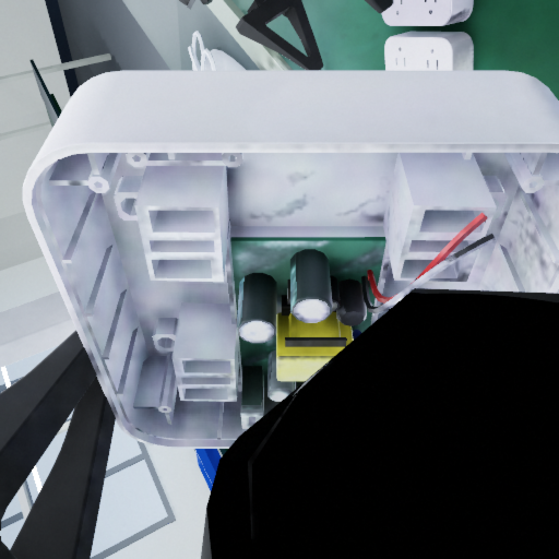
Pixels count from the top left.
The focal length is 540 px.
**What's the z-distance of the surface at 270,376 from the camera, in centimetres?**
About 13.8cm.

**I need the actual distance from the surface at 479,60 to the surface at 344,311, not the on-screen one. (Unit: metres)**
Best guess: 0.434m.

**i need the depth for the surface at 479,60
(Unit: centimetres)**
Around 47.0cm.

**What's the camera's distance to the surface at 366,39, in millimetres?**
It's roughly 594mm from the lens.

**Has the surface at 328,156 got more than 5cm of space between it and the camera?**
yep

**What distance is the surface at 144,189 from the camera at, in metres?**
I'd estimate 0.095m.

